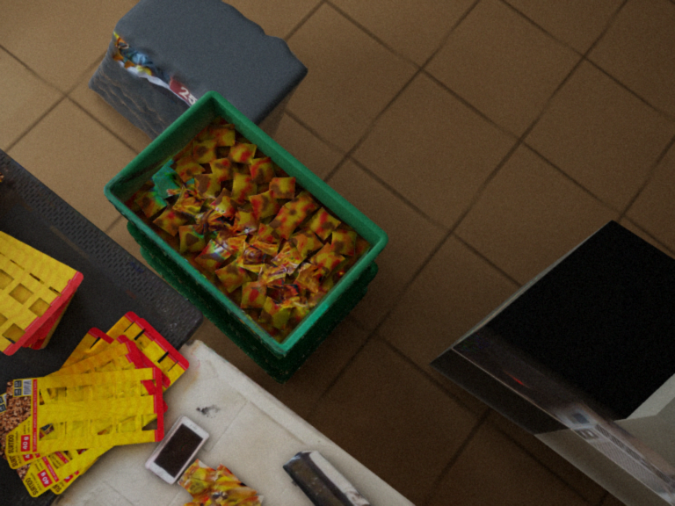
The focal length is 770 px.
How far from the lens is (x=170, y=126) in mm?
1934

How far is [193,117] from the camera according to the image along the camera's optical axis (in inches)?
77.45

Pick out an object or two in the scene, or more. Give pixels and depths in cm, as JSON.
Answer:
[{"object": "green plastic crate", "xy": [210, 106], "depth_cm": 200.5}, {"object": "fanned yellow cards", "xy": [18, 407], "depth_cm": 167.9}, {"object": "white phone", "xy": [173, 459], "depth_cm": 169.2}]

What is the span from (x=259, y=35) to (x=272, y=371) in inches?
38.94

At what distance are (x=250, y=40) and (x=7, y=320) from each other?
1075mm

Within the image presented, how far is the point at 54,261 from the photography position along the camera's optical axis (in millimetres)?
1711

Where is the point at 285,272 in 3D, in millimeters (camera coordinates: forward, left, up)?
(1915, 131, -49)

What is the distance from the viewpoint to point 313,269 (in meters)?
1.924

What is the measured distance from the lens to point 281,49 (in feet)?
7.369

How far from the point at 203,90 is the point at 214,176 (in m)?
0.363

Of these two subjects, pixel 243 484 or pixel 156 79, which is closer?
pixel 243 484

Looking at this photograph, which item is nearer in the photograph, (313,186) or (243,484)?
(243,484)

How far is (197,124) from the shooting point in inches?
79.38

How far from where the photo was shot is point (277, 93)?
2206 mm

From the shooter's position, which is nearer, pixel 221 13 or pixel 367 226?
pixel 367 226

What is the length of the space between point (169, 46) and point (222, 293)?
2.701ft

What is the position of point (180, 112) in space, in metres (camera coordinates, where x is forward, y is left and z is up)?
(2.344, 0.479, 0.428)

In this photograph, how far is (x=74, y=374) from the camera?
67.31 inches
